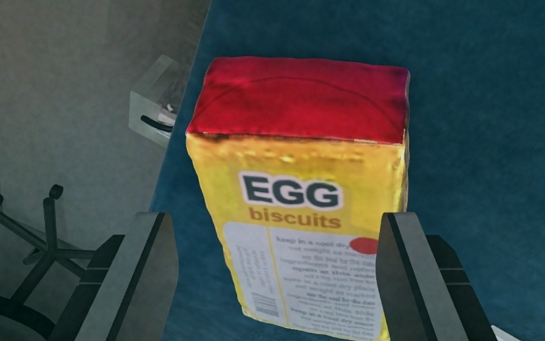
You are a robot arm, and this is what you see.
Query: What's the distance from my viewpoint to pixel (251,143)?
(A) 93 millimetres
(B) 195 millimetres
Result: (B)
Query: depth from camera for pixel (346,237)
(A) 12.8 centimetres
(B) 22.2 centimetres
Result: (B)
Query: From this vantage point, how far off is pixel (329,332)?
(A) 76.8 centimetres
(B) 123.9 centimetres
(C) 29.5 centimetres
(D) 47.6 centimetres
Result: (C)
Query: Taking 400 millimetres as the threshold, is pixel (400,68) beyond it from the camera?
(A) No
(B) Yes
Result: (A)
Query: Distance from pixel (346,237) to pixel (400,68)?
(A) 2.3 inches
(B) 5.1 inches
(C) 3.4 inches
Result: (C)
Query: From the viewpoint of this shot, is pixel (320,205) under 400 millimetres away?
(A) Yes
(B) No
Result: (A)
